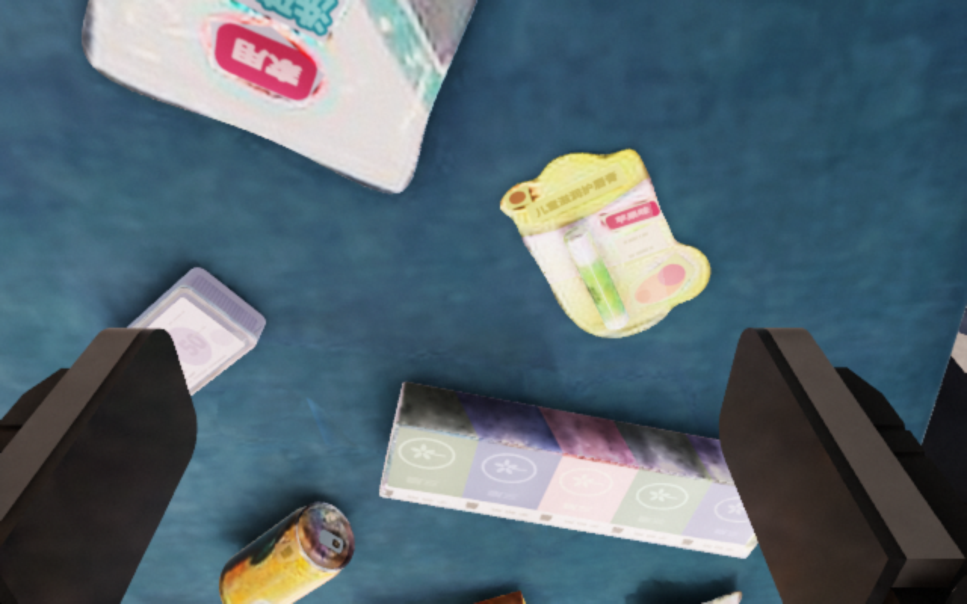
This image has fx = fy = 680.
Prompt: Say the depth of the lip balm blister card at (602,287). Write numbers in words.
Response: four hundred one millimetres

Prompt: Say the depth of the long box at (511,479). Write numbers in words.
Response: four hundred sixty-six millimetres

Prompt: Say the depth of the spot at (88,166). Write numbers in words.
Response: three hundred eighty-five millimetres

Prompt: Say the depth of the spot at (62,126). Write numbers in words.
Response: three hundred seventy-two millimetres

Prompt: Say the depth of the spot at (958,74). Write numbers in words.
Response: three hundred forty-one millimetres

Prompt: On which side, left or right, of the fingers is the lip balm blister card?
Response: right

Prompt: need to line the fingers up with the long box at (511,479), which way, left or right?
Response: right

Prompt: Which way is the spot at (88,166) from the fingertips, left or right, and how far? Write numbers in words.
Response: left two hundred twenty millimetres

